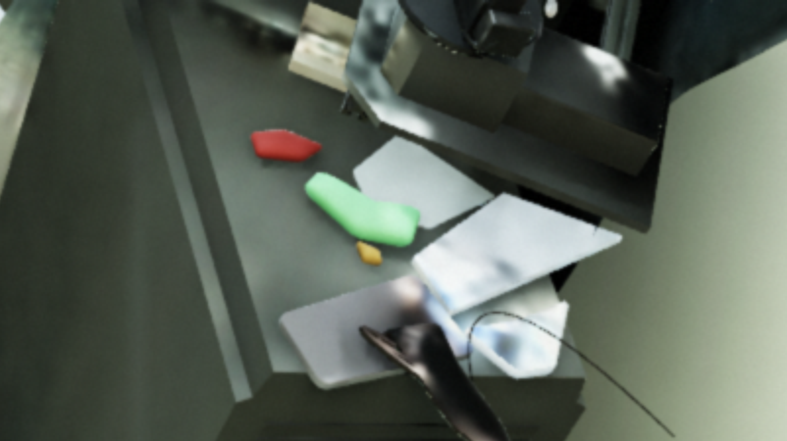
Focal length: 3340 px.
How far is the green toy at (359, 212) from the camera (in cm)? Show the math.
Actual size ≈ 8.5 cm
Endpoints: (306, 192), (414, 233)
Size in pixels = sqrt((414 - 306)^2 + (233 - 192)^2) = 116 px
Depth = focal length * actual size / size in pixels = 3340 * 8.5 / 116 = 244.7 cm
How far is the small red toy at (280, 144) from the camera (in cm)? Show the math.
Actual size ≈ 5.5 cm
Endpoints: (251, 141), (321, 150)
Size in pixels = sqrt((321 - 251)^2 + (150 - 141)^2) = 71 px
Depth = focal length * actual size / size in pixels = 3340 * 5.5 / 71 = 258.7 cm
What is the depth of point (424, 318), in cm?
241.4
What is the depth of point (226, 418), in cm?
237.3
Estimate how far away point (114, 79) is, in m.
2.595
